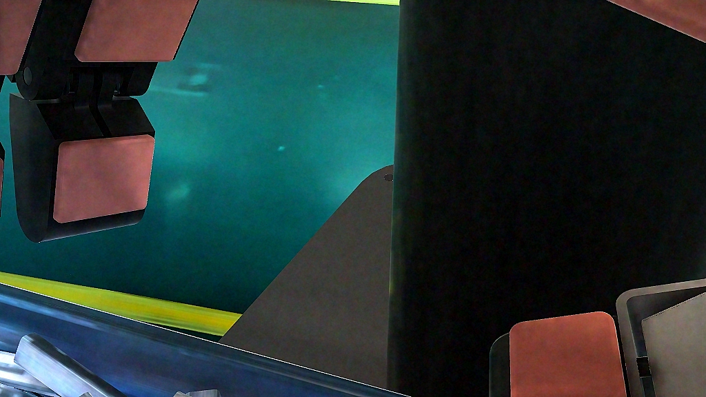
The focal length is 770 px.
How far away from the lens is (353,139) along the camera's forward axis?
1.611 meters

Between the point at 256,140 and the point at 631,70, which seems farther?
the point at 256,140

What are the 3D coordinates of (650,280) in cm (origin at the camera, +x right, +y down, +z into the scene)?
(12.4, 3.4, 32.1)

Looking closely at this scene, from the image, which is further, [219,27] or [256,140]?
[219,27]

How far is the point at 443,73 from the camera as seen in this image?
0.298m

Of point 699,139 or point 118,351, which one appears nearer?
point 118,351

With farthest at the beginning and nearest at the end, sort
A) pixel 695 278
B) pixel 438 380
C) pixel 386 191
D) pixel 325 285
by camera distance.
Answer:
pixel 386 191 → pixel 325 285 → pixel 438 380 → pixel 695 278

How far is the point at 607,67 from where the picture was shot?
0.257m

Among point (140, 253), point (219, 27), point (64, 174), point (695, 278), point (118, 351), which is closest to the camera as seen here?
point (64, 174)

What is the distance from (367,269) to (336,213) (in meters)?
0.090

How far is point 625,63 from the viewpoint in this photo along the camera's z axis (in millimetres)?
255

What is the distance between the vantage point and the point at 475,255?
0.334 m

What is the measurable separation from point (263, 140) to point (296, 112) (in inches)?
4.84

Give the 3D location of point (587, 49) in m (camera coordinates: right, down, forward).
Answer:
(0.077, -0.049, 0.255)

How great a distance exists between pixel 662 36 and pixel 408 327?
21.3cm

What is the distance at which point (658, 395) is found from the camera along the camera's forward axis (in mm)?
141

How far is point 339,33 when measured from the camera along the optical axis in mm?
1969

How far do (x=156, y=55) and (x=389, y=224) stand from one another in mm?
644

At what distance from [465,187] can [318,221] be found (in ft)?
3.618

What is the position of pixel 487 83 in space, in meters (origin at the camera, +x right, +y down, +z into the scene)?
(0.049, -0.042, 0.282)

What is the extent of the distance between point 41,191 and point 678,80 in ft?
0.659

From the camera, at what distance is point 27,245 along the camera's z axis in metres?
1.367

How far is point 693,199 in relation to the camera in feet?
0.970
